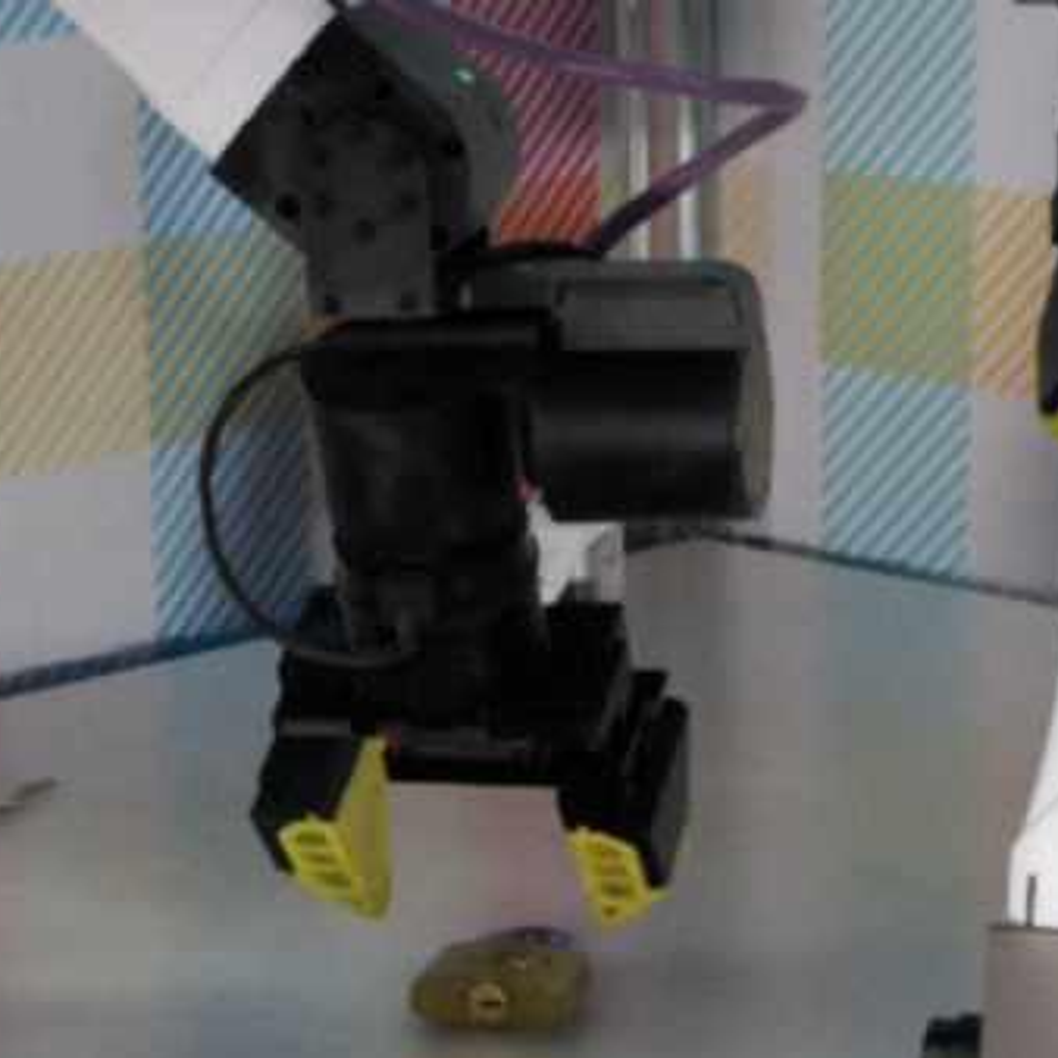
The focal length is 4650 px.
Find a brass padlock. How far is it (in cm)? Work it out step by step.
Location: (461, 996)
Edges: (417, 979), (591, 979)
Span in the image = 591 − 417 = 174 px
Physical span ≈ 5.5 cm
Depth = focal length × physical span ÷ span in the image = 4650 × 5.5 ÷ 174 = 147.0 cm
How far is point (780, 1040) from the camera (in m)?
1.404
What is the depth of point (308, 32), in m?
1.255
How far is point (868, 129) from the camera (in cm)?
201.5
